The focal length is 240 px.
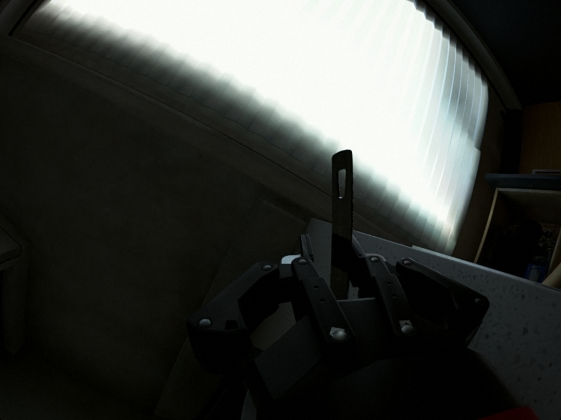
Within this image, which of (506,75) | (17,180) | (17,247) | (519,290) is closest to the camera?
(519,290)

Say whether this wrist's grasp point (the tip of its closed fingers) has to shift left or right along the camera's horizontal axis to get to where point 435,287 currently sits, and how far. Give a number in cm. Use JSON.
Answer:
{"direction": "right", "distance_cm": 4.5}

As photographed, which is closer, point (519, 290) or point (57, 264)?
point (519, 290)

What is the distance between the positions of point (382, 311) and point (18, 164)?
2.135 ft

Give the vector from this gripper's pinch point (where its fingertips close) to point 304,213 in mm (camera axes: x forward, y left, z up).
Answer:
(300, -15, 21)

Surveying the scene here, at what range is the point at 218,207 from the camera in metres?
0.425

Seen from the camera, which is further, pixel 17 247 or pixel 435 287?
pixel 17 247

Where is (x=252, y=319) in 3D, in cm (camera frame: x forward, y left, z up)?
(10.5, 1.3, -5.1)

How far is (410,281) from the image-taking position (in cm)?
11.6

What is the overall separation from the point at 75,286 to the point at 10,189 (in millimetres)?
274

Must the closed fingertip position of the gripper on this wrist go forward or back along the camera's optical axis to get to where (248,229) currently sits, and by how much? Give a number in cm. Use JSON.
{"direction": "forward", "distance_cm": 25.2}

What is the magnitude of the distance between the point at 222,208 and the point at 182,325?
10.13 inches

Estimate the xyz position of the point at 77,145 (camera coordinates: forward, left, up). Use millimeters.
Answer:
(335, 389, 123)

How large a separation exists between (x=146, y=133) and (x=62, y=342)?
0.531 m

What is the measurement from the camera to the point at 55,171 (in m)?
0.323

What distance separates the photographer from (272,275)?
11.4 centimetres

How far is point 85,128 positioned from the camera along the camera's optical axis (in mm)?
336

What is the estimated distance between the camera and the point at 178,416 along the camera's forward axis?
0.414 metres

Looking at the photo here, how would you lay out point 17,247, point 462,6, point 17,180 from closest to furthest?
1. point 17,247
2. point 17,180
3. point 462,6

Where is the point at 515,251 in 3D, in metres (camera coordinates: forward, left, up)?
(0.463, -0.698, -0.124)

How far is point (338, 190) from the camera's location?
0.506 feet

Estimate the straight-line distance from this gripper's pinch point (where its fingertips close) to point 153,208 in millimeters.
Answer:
342

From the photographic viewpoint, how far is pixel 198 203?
1.358 ft

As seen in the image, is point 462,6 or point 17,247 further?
point 462,6

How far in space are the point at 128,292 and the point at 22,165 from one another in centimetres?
37.0

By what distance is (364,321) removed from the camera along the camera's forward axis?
82 millimetres

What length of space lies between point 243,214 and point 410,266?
1.158ft
